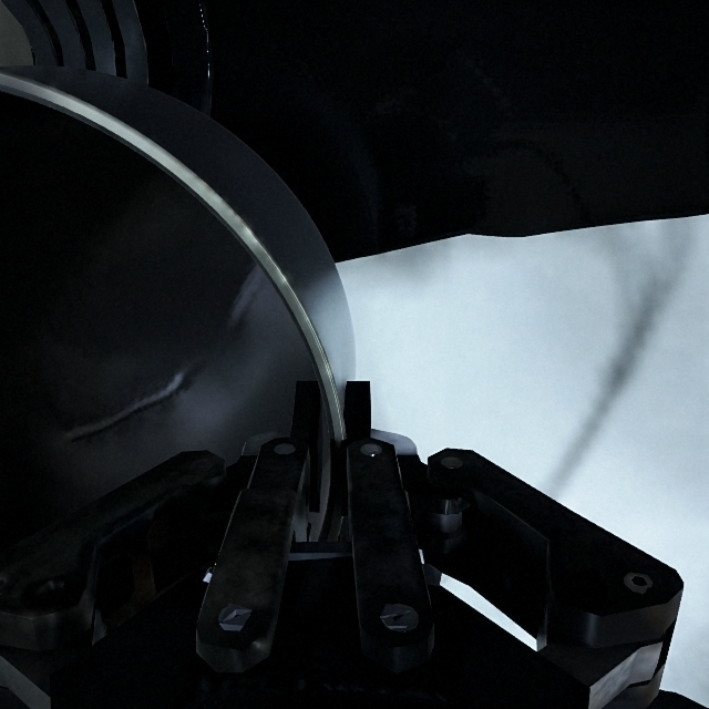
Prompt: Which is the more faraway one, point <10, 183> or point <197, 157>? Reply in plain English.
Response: Point <10, 183> sits farther back.

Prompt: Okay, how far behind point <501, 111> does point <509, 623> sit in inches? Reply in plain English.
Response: 4.1 inches behind.

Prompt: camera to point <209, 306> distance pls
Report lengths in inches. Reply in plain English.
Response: The depth is 9.7 inches.

